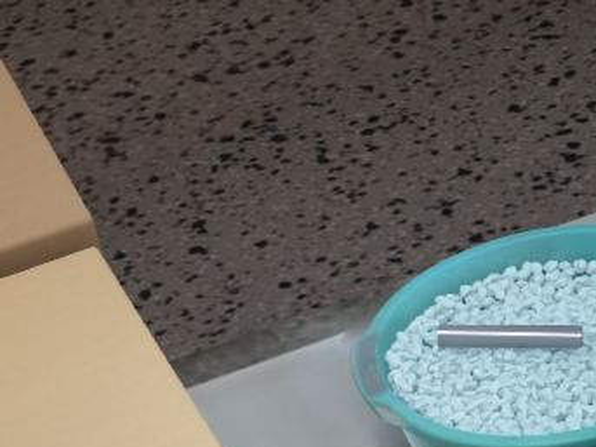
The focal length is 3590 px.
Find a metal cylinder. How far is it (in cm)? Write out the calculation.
Position in the image: (499, 333)
Opposite edges: (437, 336), (583, 336)
Size in pixels = 583 - 437 = 146 px
Real size ≈ 11.9 cm
Depth = focal length · real size / size in pixels = 3590 · 11.9 / 146 = 292.6 cm
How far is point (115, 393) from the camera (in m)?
1.856
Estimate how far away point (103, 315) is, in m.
1.919
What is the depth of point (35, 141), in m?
2.063
